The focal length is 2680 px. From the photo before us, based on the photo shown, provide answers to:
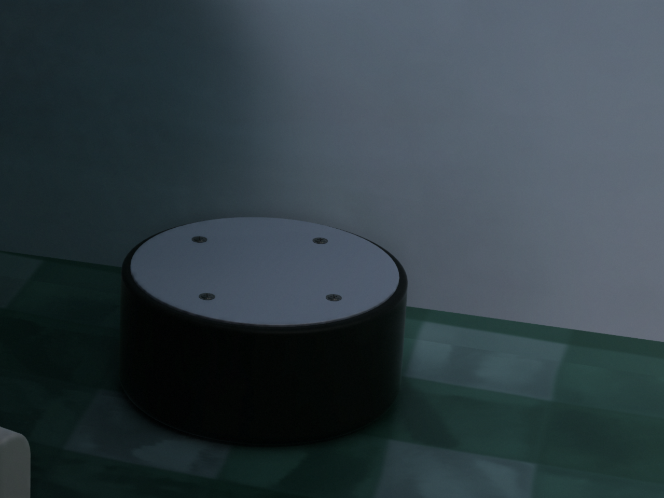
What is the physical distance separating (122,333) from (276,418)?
42 mm

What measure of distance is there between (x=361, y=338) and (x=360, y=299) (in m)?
0.01

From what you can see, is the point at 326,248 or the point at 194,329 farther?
the point at 326,248

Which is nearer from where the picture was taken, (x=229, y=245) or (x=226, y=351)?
(x=226, y=351)

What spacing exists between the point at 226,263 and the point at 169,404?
0.117 feet

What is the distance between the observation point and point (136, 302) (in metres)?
0.57

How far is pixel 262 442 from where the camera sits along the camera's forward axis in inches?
22.22

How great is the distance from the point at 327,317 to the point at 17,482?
0.08m

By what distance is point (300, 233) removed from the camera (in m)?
0.60

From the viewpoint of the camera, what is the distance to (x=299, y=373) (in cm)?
55.9

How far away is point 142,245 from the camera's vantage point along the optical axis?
0.59 meters

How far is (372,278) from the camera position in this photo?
0.58 m

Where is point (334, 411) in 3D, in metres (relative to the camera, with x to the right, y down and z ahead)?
(0.000, 0.034, 0.566)

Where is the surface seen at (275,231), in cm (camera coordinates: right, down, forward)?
(-1.3, -0.4, 60.2)

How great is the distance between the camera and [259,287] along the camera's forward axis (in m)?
0.57

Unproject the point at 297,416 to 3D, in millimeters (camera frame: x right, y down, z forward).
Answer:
(-7, 35, 563)

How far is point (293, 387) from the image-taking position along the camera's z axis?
1.837 feet

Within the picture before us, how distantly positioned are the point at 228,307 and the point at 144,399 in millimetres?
29

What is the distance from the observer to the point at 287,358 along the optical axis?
0.56 metres

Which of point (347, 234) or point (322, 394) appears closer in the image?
point (322, 394)
